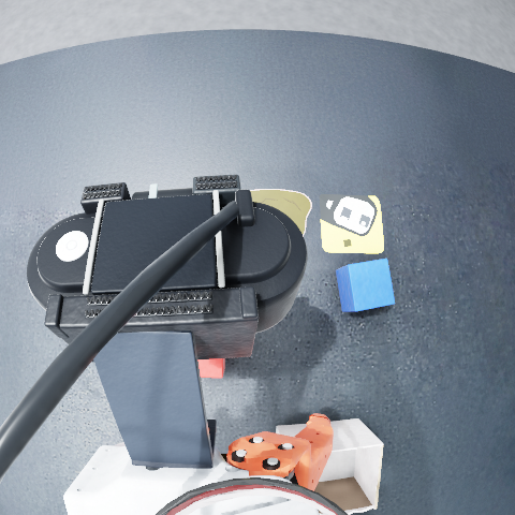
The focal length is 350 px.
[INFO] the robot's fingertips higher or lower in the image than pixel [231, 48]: lower
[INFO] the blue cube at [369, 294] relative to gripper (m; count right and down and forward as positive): (+0.092, -0.061, +0.033)
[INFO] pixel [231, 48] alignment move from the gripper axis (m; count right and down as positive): (+0.006, -0.270)
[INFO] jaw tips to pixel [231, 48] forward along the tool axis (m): 0.089
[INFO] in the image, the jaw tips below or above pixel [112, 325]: below
